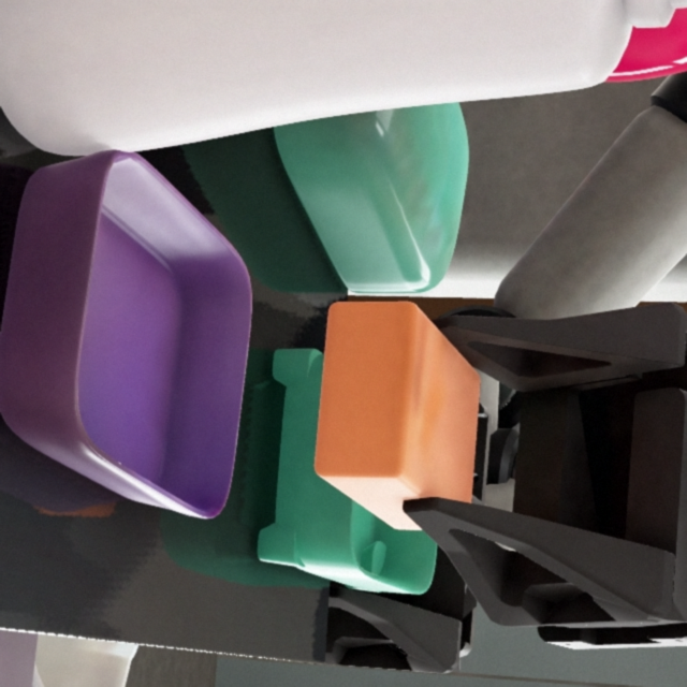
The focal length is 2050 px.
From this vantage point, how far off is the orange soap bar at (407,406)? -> 0.564 m
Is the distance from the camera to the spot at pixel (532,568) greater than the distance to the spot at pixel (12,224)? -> yes
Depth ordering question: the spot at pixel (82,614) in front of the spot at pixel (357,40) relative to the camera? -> no
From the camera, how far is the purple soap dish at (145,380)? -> 0.558 m
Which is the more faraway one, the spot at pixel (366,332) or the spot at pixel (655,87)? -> the spot at pixel (655,87)
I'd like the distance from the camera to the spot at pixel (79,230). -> 0.479 m
